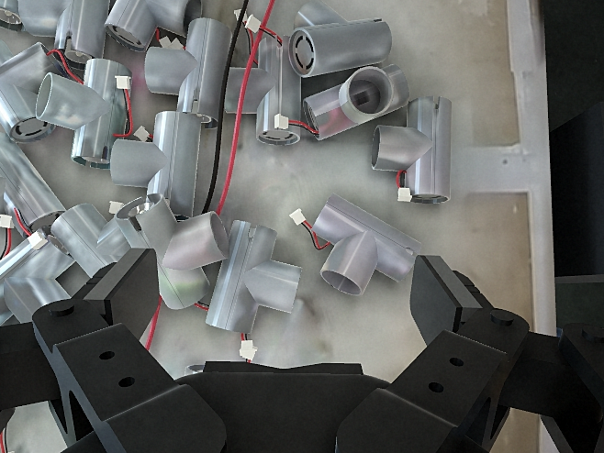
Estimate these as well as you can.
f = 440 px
The real-world distance between the point at (218, 65) and the grey housing located at (134, 15) is approximately 72 mm.
The straight-line distance between the point at (434, 24) and the point at (174, 256) is 278 mm.
The depth at the point at (174, 256) is 274 mm.
